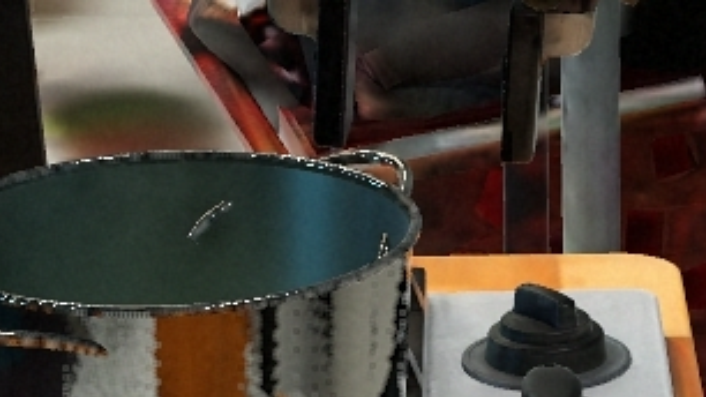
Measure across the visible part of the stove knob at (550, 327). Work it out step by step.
True span ≈ 3.4 cm
Opposite edges: (489, 330), (602, 325)
Span in the image = √((602 - 489)² + (330 - 325)²) = 113 px
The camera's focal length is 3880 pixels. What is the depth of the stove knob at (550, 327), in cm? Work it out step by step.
Depth = focal length × true span / span in the image = 3880 × 3.4 / 113 = 116.7 cm
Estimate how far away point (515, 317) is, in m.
1.149
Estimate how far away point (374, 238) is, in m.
1.045
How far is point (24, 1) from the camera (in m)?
1.197
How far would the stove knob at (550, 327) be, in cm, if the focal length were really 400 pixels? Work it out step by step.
Depth = focal length × true span / span in the image = 400 × 3.4 / 113 = 12.0 cm
